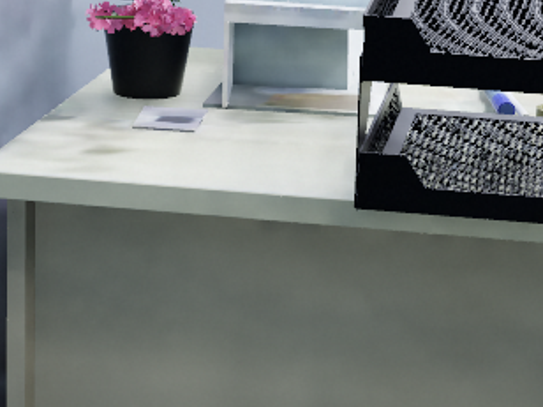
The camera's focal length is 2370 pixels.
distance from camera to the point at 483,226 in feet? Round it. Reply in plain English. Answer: The point at 483,226 sits 7 feet from the camera.
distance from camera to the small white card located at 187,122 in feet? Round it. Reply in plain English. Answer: The small white card located at 187,122 sits 8 feet from the camera.
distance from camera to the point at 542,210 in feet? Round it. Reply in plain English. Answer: The point at 542,210 sits 7 feet from the camera.
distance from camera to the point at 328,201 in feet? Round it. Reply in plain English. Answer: The point at 328,201 sits 7 feet from the camera.
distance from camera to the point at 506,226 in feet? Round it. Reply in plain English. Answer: The point at 506,226 sits 7 feet from the camera.
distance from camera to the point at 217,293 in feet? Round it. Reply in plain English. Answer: The point at 217,293 sits 7 feet from the camera.
